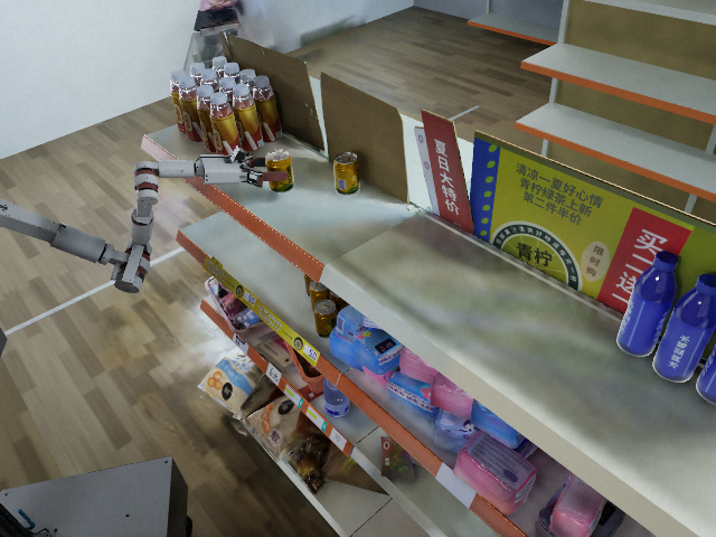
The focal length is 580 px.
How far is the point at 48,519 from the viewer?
1.81m

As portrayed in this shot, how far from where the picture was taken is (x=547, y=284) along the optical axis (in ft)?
3.82

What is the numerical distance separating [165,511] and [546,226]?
57.42 inches

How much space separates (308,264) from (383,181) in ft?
1.06

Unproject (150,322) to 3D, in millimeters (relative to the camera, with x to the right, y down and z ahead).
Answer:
(-1089, 285, 3026)

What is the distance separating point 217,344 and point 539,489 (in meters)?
1.98

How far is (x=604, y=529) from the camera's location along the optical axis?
3.536 ft

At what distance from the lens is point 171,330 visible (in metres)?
2.97

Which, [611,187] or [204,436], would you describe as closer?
[611,187]

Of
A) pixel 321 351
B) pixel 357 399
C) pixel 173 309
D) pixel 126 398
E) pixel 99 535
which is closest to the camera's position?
pixel 357 399

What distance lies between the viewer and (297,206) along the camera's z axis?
4.705 ft

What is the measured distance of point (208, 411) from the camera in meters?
2.57

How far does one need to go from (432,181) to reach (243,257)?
0.83 m

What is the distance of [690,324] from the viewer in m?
0.88

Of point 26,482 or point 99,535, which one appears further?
point 26,482

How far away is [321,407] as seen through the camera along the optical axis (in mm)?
1818

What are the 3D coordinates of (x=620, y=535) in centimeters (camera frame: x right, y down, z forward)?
(51.6, 52.5, 113.4)
